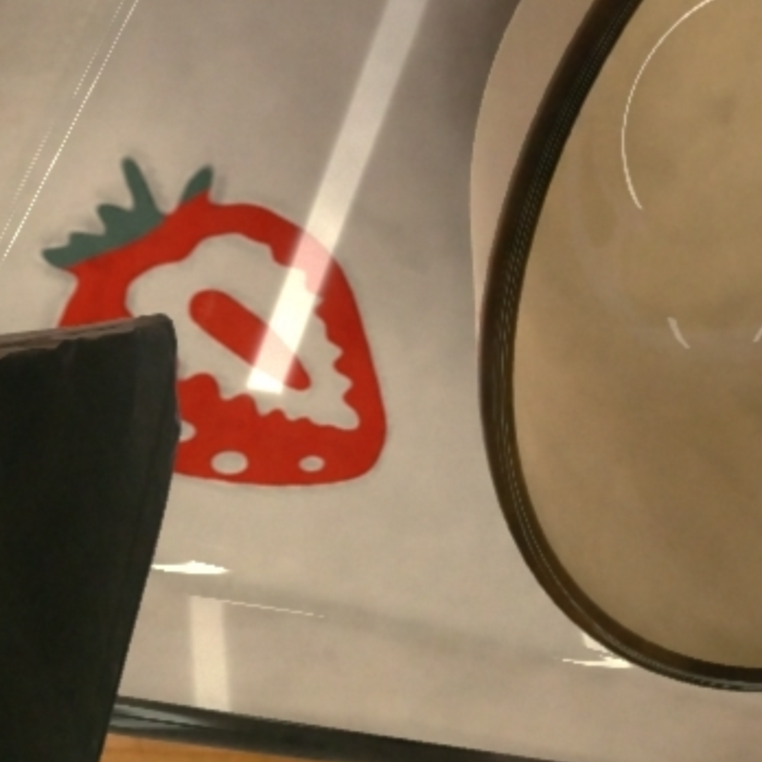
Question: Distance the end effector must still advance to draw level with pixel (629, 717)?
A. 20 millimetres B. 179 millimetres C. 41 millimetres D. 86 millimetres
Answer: C.

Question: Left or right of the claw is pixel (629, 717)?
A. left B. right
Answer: B.

